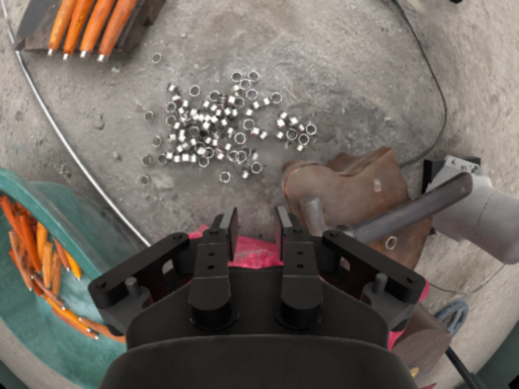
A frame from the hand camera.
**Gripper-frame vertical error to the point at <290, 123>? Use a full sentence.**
In gripper coordinates, the vertical correction needed to align with the point at <290, 123> is 7.2 cm up.

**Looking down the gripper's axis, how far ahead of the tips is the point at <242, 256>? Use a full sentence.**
The forward offset of the point at <242, 256> from the gripper's fingertips along the approach axis is 12.1 cm.

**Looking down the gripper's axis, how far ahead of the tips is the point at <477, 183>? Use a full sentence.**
The forward offset of the point at <477, 183> from the gripper's fingertips along the approach axis is 12.5 cm.

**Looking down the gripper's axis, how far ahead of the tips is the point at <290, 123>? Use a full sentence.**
The forward offset of the point at <290, 123> from the gripper's fingertips along the approach axis is 22.4 cm.

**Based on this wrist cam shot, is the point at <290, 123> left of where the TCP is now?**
no

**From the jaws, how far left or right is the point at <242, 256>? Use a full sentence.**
Seen from the wrist camera, the point at <242, 256> is offset from the fingertips by 1.8 cm to the left.

